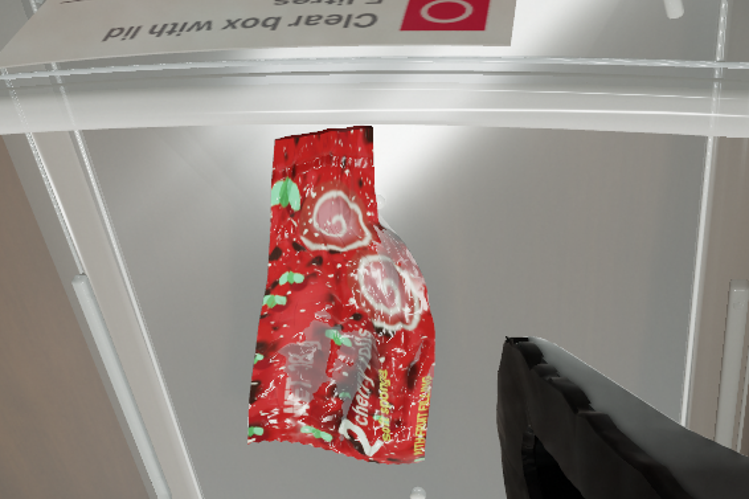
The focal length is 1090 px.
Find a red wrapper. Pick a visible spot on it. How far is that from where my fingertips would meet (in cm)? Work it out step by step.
Where the fingertips would meet: at (218, 374), depth: about 14.5 cm
Red wrapper: at (318, 223), depth: about 27.9 cm
Forward = object depth - fingertip depth = 27.9 - 14.5 = 13.4 cm
Right of the fingertips: about 2.2 cm
Down from the fingertips: about -2.4 cm
Straight-line distance = sqrt(forward^2 + right^2 + down^2) = sqrt(13.4^2 + 2.2^2 + (-2.4)^2) = 13.8 cm
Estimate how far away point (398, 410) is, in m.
0.325
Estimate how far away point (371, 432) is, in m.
0.332
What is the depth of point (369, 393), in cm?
32.3
